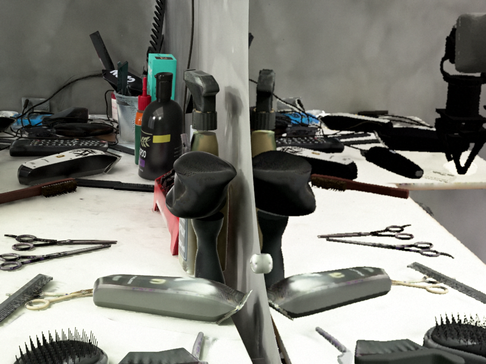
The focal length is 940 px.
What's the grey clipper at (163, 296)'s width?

Probably around 1.9 in.

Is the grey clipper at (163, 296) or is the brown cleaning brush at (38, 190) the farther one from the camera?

I think the brown cleaning brush.

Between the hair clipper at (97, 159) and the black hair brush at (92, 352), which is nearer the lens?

It looks like the black hair brush is nearer.

